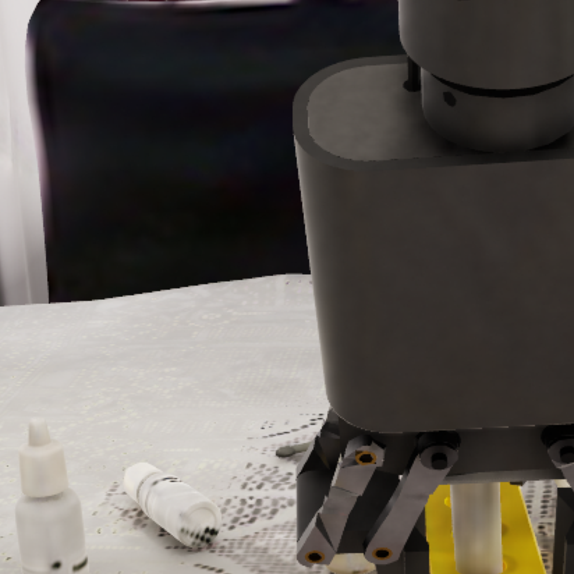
What is the depth value of the test tube at (475, 521) (centimeters)? Just the number.
49.9
From where this photo was taken, how far away is the spot at (358, 71) (centimeters)? Just the number.
37.2
Distance from camera to the spot at (121, 109): does it exceed 80 centimetres? True or false?
True
how far between the spot at (424, 2) and the test tube at (475, 521)
[centimeters] Just the number.
22.5
Does the spot at (109, 545) or the spot at (424, 2) sit farther from the camera?
spot at (109, 545)
dist the spot at (247, 367) to the spot at (109, 545) (centimeters)? Just the number.
24.5
